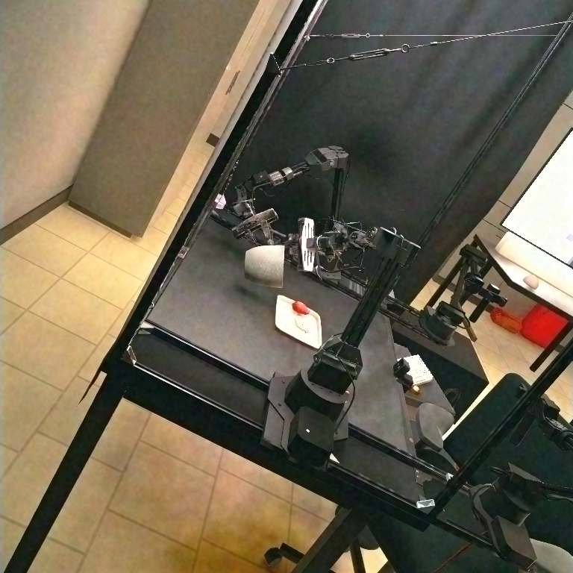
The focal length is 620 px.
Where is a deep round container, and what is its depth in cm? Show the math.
Pixel: (261, 269)
Edges: (262, 285), (265, 245)
Apparent span = √((265 − 262)² + (285 − 245)²) = 40 px
Physical span ≈ 11.4 cm
Depth = focal length × physical span ÷ apparent span = 620 × 11.4 ÷ 40 = 176.7 cm
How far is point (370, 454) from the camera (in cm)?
145.6
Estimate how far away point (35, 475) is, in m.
1.872
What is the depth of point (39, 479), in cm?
187.0
